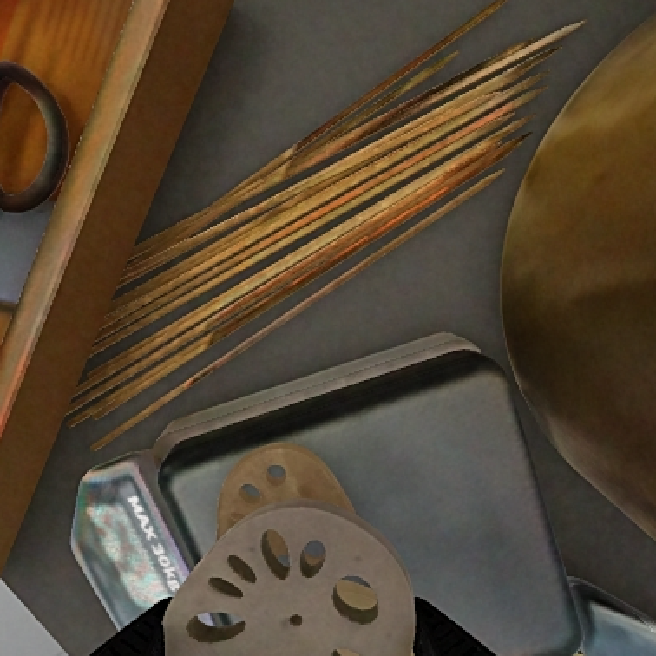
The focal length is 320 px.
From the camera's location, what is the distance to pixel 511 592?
0.535ft

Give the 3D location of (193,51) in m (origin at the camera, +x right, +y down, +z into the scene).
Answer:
(-0.056, -0.113, 0.115)

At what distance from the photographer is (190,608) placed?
9.0cm

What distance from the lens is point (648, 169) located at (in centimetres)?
10.5

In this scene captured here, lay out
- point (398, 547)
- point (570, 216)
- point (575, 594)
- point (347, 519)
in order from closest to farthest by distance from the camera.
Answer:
1. point (347, 519)
2. point (570, 216)
3. point (398, 547)
4. point (575, 594)

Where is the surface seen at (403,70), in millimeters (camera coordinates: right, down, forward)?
(31, -120, 144)

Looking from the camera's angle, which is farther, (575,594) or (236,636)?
(575,594)

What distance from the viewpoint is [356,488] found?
0.469 ft

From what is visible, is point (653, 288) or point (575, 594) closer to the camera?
point (653, 288)

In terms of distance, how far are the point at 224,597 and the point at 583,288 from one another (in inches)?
5.90

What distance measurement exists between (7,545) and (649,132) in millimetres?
324

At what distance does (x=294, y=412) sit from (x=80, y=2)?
0.176 meters

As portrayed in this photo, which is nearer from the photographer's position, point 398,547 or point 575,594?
point 398,547

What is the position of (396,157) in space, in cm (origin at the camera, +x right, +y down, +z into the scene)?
(2.8, -8.1, 14.8)

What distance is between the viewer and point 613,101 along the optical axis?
12.6cm

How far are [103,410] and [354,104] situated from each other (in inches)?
7.76

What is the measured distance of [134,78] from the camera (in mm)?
96

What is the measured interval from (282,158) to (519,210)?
0.113 meters

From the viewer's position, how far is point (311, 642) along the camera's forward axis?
9.8cm

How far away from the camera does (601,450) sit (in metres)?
0.137

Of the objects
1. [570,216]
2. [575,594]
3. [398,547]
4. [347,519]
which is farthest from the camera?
[575,594]

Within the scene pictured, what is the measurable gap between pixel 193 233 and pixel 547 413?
7.38 inches

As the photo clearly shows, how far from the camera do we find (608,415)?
0.408 ft
